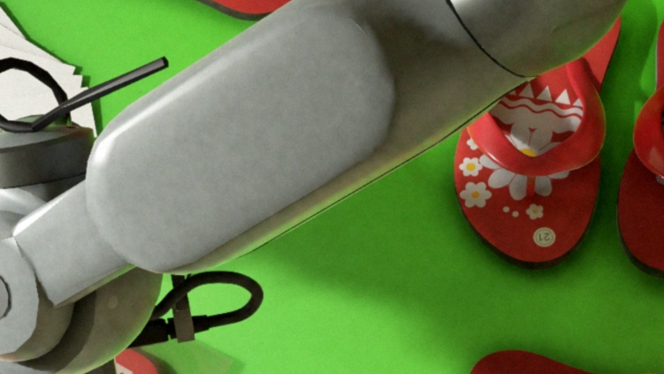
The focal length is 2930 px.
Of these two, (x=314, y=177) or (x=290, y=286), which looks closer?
(x=314, y=177)

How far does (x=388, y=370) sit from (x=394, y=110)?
39.8 cm

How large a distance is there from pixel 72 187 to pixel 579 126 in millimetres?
369

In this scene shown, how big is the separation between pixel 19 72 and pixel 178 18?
0.091 metres

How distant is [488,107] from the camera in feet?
3.740

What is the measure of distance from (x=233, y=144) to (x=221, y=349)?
372 mm

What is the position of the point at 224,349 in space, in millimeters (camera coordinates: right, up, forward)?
(-55, -83, 1496)

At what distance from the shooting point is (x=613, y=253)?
150.5cm

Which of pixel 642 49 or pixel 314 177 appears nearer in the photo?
pixel 314 177

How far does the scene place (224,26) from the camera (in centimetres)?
159.1

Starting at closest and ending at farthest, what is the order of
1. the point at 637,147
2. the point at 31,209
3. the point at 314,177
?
the point at 314,177 < the point at 31,209 < the point at 637,147

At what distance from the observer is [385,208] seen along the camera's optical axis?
152.8cm

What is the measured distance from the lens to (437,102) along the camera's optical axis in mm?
1108

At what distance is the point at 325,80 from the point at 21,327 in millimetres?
185

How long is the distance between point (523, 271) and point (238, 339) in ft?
0.494

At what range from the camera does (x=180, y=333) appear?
1.317 m

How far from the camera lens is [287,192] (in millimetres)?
1133

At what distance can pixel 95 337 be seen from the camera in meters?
1.220

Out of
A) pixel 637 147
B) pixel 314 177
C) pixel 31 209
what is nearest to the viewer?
pixel 314 177

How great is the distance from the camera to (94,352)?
1227 mm

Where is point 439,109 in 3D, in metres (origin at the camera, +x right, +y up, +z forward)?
(0.041, 0.029, 1.110)

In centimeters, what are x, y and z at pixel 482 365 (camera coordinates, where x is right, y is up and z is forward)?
(7.5, -8.9, 146.5)

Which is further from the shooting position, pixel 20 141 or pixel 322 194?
pixel 20 141
